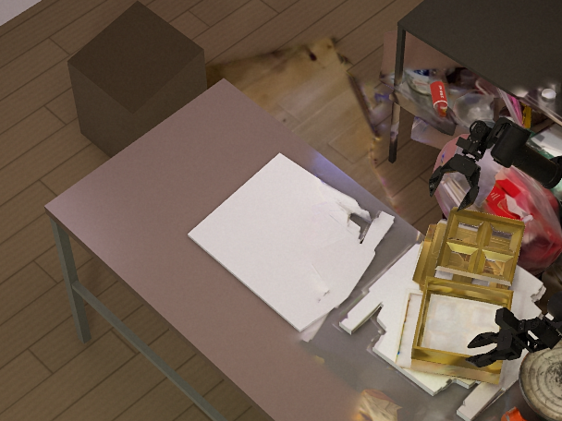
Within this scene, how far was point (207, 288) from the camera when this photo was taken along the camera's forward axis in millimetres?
4403

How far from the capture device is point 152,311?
438.7 cm

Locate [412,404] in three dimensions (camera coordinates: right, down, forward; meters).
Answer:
(0.384, 0.567, 4.141)

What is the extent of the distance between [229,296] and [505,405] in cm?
89.9

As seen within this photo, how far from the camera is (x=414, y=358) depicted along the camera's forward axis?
413.9 centimetres

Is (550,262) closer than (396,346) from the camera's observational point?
No

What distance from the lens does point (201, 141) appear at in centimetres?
476.8

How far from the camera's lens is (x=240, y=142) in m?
4.763

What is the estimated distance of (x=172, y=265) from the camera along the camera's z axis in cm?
445.8

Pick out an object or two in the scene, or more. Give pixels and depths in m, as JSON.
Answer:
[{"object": "gold box tray", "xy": [488, 378], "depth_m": 4.138}, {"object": "red container", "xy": [433, 87], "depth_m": 5.323}, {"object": "gold compartment tray", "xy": [502, 255], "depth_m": 4.417}]

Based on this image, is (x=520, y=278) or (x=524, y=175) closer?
(x=520, y=278)

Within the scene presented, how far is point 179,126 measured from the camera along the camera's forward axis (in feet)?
15.789

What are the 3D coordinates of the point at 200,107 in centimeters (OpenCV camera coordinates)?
(-27.6, -35.2, 486.2)

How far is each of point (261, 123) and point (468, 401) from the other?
4.115ft

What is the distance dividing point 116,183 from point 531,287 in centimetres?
138.4

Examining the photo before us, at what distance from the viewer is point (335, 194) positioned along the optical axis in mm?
4610

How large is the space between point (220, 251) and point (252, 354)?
38.8cm
